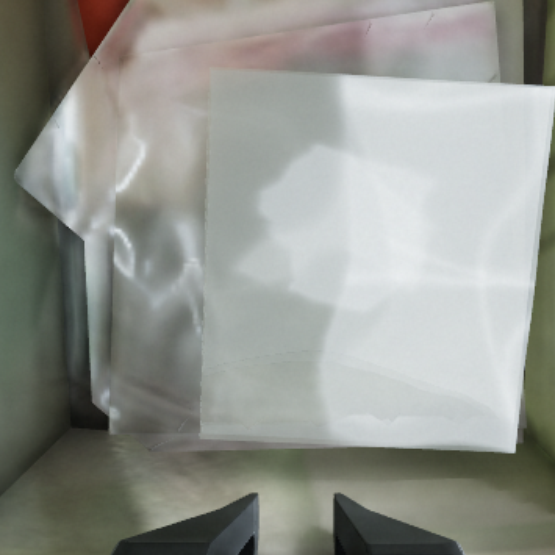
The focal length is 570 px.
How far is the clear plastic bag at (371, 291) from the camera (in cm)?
20.0
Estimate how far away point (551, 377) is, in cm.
22.8
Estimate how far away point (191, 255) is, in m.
0.205
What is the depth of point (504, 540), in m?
0.183
